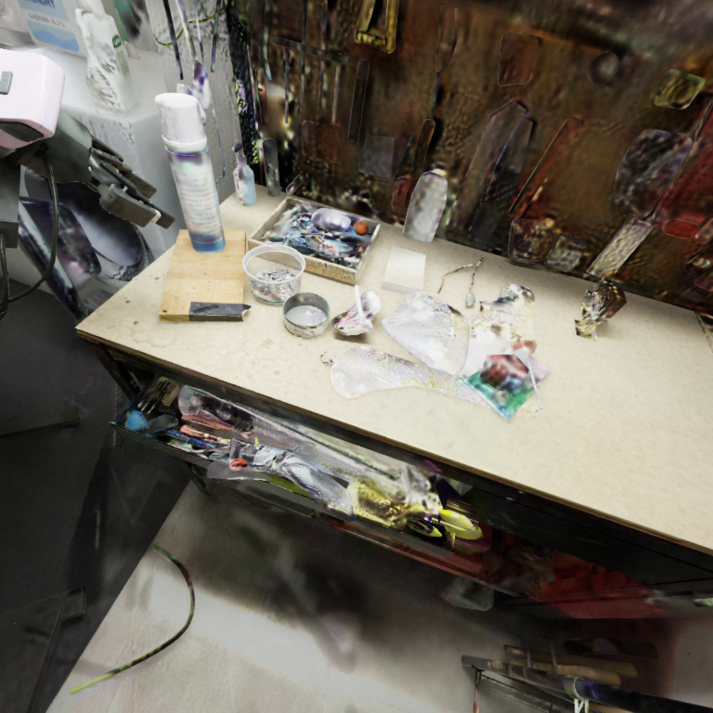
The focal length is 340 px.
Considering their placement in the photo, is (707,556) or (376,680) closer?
(707,556)

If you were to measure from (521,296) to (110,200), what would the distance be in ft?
2.49

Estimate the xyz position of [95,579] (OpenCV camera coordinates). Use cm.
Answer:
(-83.0, 70.9, 107.8)

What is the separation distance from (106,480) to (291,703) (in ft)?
3.14

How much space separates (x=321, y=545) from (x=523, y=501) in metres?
0.90

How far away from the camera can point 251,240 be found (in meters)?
0.71

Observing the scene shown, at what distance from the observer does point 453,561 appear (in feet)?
3.36

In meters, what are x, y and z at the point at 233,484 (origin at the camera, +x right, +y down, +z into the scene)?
(-0.403, 0.418, 1.111)

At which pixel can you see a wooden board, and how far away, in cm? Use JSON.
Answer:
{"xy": [188, 298], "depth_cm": 61.6}

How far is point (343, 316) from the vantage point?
2.085 feet

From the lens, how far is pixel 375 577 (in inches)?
47.04

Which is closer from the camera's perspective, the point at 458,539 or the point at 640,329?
the point at 640,329

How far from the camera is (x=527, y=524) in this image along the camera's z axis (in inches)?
24.59

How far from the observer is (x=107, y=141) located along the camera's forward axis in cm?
96.8

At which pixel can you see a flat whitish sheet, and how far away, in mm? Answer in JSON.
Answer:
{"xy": [359, 364], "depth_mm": 595}

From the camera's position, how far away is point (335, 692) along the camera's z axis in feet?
3.30

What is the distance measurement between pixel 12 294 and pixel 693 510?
8.523ft

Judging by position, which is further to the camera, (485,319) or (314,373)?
(485,319)

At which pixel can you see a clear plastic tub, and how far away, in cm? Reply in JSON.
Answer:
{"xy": [288, 261], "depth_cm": 69.4}

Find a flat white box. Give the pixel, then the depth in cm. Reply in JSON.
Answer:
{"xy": [409, 271], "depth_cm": 75.4}

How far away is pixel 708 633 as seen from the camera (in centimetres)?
90.6
